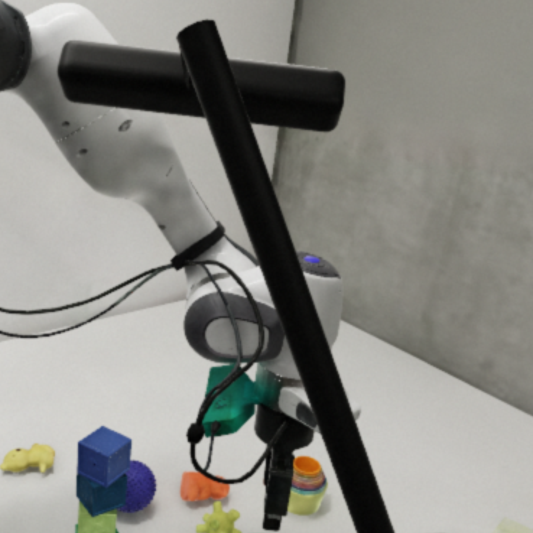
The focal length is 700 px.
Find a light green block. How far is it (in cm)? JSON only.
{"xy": [104, 525], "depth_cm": 101.3}
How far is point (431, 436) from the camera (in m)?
1.50
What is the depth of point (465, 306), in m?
1.71
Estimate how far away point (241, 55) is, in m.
1.81
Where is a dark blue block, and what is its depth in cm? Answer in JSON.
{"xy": [87, 488], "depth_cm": 99.4}
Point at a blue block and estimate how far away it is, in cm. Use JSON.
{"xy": [104, 460], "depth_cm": 95.8}
